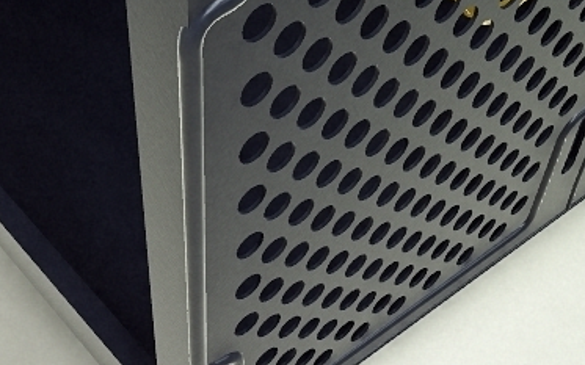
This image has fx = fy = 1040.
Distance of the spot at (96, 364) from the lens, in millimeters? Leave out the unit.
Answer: 235
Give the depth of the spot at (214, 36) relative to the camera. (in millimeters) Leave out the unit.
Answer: 126
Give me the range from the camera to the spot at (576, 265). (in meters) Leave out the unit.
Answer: 0.262
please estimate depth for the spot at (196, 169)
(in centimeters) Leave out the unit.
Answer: 13.9
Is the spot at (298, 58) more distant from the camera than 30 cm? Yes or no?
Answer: No
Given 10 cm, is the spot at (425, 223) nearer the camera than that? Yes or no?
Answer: No
